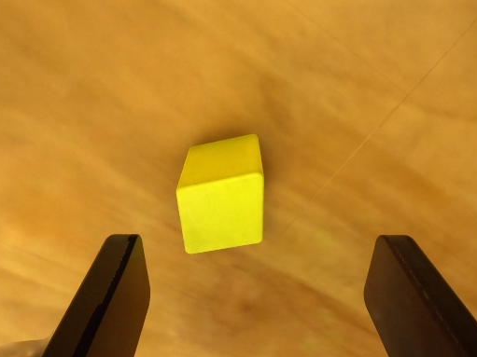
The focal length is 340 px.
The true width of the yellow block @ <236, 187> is 2.9 centimetres.
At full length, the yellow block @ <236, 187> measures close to 4.2 centimetres.
